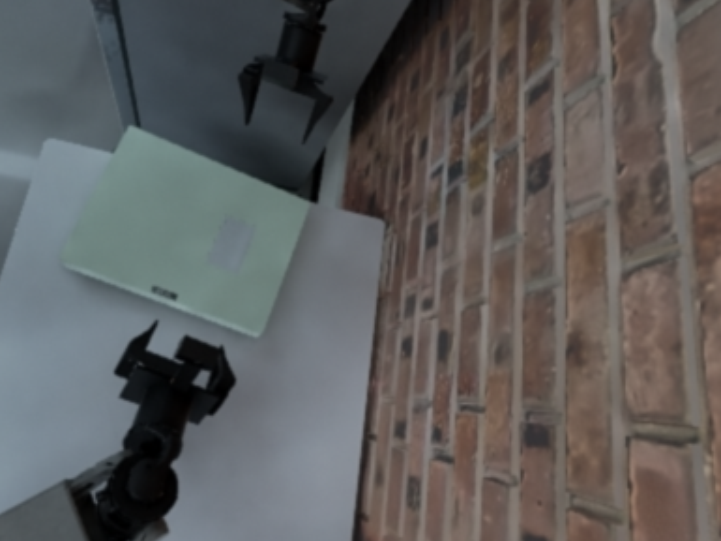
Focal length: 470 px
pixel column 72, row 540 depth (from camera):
395 mm
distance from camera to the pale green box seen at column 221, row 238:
730 mm
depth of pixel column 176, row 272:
698 mm
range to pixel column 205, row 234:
723 mm
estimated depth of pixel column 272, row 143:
1333 mm
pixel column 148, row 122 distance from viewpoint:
1247 mm
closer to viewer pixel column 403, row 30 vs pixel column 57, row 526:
Pixel column 57, row 526
